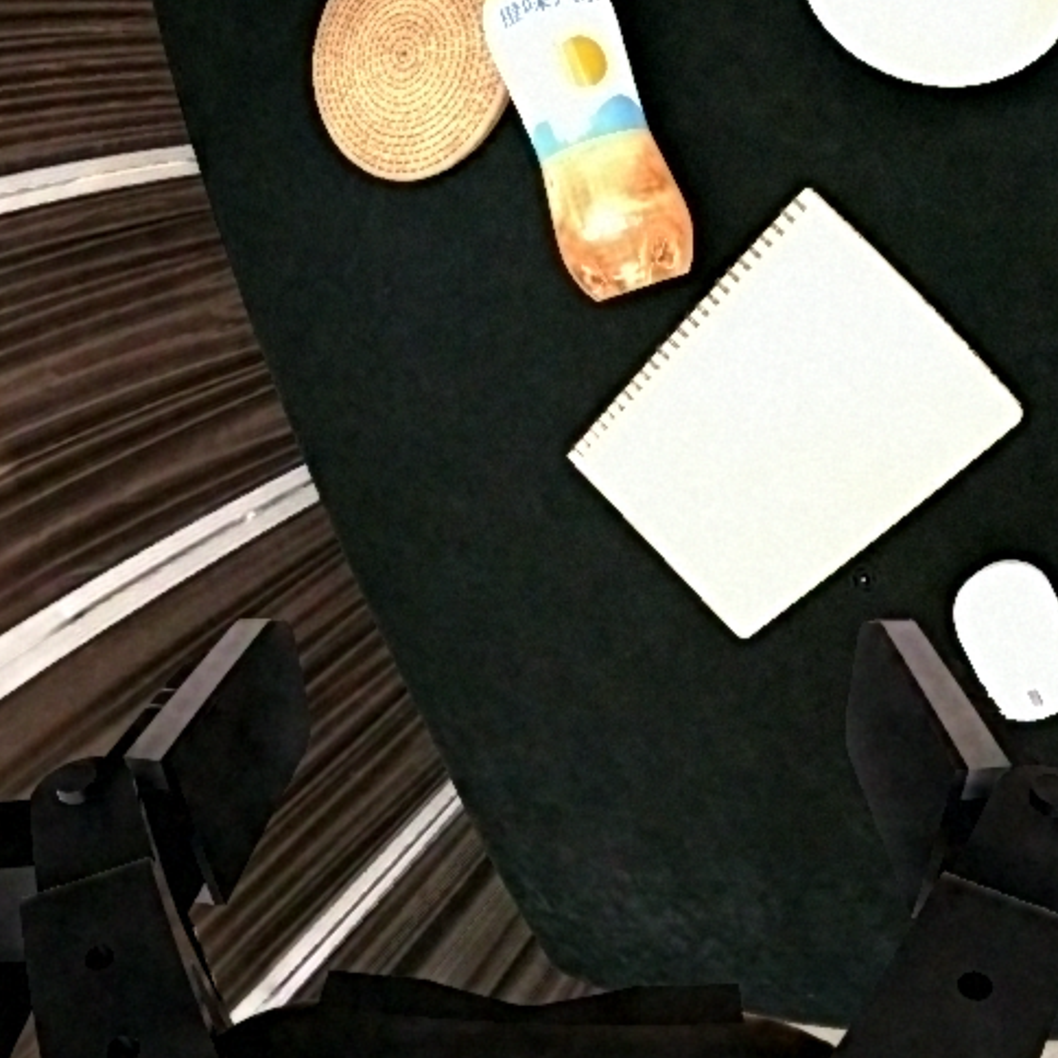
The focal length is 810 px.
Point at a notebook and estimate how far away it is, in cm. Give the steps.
Position in the image: (704, 440)
Opposite edges: (686, 314), (889, 528)
Apparent span = √((889 − 686)² + (528 − 314)²) = 295 px
Actual span ≈ 15.6 cm
Distance from the camera = focal length × actual span ÷ apparent span = 810 × 15.6 ÷ 295 = 42.8 cm
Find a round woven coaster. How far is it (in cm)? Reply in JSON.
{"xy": [416, 53], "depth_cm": 40.0}
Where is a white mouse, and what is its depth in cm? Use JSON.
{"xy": [1021, 608], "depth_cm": 38.0}
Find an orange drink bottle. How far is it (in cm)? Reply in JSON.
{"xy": [569, 31], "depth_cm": 31.8}
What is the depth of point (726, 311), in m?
0.403
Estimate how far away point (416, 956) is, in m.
1.003
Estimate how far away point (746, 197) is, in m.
0.378
